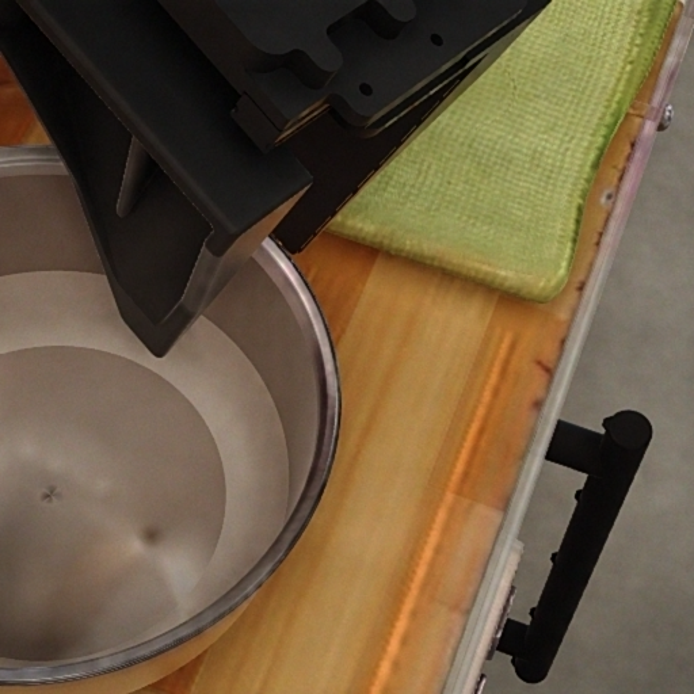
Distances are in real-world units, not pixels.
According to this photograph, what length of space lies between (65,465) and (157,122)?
11.3cm

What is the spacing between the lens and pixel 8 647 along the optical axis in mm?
369

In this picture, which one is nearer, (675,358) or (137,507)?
(137,507)

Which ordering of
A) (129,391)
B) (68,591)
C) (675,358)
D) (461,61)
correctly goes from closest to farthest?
(461,61) → (68,591) → (129,391) → (675,358)

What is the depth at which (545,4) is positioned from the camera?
34.4cm

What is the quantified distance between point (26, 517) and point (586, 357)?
0.683 meters

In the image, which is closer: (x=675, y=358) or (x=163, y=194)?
(x=163, y=194)

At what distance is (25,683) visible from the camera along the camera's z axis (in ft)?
1.042

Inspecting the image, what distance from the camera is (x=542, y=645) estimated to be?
27.06 inches

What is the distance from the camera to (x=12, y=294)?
40.4 cm

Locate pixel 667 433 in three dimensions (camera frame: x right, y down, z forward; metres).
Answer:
(0.178, 0.048, 1.013)

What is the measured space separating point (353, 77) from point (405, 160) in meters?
0.127

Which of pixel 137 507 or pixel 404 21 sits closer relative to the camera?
pixel 404 21

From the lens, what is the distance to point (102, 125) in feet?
1.103

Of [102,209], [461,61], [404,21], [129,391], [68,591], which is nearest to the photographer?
[404,21]

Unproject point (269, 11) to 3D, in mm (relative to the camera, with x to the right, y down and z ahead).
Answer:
(-12, -53, 289)

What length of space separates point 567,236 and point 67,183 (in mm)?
114

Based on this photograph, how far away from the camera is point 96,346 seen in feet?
1.330

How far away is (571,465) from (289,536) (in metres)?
0.248

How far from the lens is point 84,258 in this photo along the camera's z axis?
15.73 inches

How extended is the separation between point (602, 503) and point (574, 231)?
7.24 inches

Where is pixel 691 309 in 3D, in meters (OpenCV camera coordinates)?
(0.200, -0.022, 1.056)

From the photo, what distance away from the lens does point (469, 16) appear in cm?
31.7
